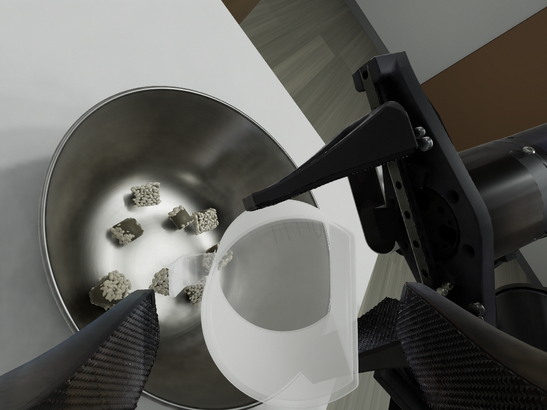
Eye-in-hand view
Which way is the grain-covered cube located at x=204, y=219 from the fingertips, left or right, and how far?

Probably 6 cm to the left.

alignment move for the point at x=60, y=198?

Move 13 cm to the left and 1 cm up.

what's the forward distance to the grain-covered cube located at x=204, y=219 from the fingertips along the gripper's pointing direction

19 cm in the pointing direction.

Project the fingertip-to-point at x=120, y=295 vector onto the approach axis: how long is it?

The point at x=120, y=295: 11 cm.

The point at x=423, y=271, left of the hand or right of it?

Right!

Is the pointing axis of your fingers within 5 cm of the point at x=120, y=295?

No.

What is the depth gap between the gripper fingertips and the point at x=60, y=198, along the approach direction only?

About 11 cm, forward only.

